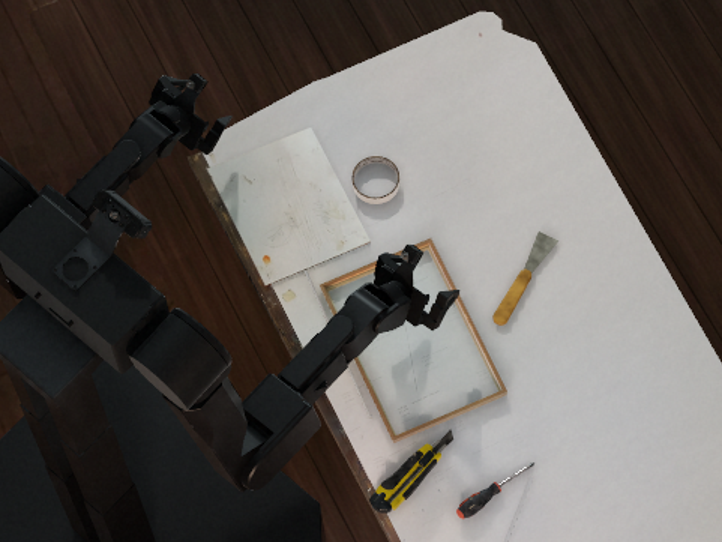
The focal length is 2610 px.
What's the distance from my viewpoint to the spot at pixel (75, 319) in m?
3.94
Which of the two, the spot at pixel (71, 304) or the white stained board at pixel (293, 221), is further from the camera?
white stained board at pixel (293, 221)
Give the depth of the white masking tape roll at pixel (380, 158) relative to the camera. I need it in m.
4.63
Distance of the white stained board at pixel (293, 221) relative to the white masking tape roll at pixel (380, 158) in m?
0.19
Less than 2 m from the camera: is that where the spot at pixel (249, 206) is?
No.
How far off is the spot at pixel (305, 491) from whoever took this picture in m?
4.89
